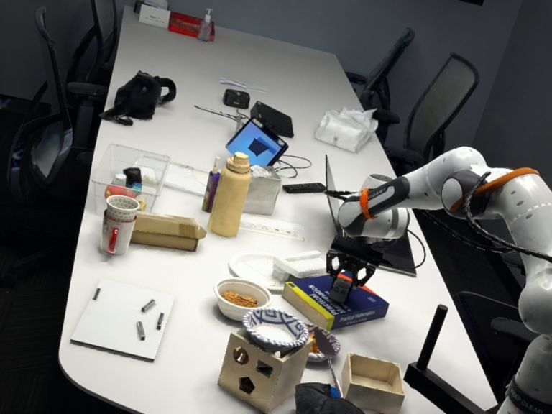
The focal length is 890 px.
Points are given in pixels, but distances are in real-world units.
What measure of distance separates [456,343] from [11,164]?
1.97 metres

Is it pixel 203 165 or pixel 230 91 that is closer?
pixel 203 165

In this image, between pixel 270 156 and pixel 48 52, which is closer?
pixel 270 156

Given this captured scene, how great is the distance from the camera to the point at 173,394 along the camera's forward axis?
1949 millimetres

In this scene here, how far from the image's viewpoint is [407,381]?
132.8 cm

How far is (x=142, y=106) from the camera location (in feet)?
11.43

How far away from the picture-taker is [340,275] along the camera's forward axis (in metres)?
2.56

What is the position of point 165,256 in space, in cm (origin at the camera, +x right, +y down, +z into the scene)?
(-31.0, 13.8, 251.2)

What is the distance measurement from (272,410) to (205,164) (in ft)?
4.56

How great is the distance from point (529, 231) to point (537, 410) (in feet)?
1.13

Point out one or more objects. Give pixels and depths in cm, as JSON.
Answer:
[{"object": "white board", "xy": [118, 326], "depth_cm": 211.6}, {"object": "remote control", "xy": [340, 297], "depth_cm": 240.6}, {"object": "chair", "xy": [48, 185], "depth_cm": 346.5}, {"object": "white bag", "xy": [359, 127], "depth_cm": 376.7}, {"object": "black bag", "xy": [137, 96], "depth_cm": 344.7}, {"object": "black rounded box", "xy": [235, 100], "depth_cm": 388.0}]

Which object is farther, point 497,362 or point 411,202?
point 497,362

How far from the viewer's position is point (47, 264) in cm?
385.7

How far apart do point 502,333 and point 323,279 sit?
2.545ft

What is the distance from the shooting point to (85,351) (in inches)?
79.29

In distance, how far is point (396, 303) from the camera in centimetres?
259.3

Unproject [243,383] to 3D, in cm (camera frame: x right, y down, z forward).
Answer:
(-7.3, 39.5, 200.2)

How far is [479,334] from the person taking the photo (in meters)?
3.24
